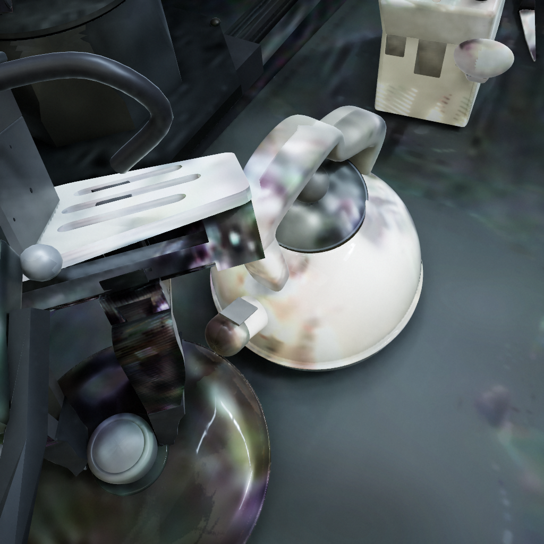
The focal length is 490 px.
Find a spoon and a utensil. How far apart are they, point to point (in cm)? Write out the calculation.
Spoon: at (488, 52), depth ≈ 25.9 cm
Utensil: at (529, 19), depth ≈ 42.5 cm
Difference across the image ≈ 15.0 cm
Depth difference = 42.5 - 25.9 = 16.6 cm
Total distance = √(difference across the image² + depth difference²) = √(15.0² + 16.6²) = 22.4 cm
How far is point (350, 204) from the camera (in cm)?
23.5
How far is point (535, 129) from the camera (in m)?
0.361
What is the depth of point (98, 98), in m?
0.296
